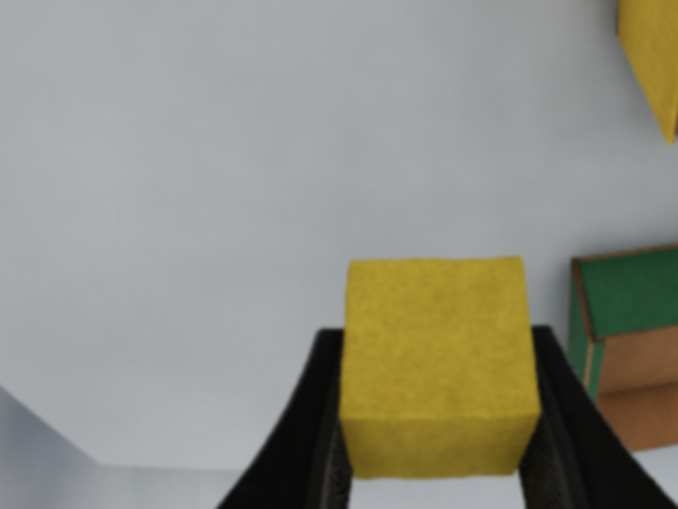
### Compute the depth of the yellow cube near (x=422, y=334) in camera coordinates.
11.3 cm.

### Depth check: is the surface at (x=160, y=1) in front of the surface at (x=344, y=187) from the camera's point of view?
Yes.

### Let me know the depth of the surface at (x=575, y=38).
19.1 cm.

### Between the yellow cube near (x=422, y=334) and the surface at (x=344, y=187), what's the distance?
14.6 cm.

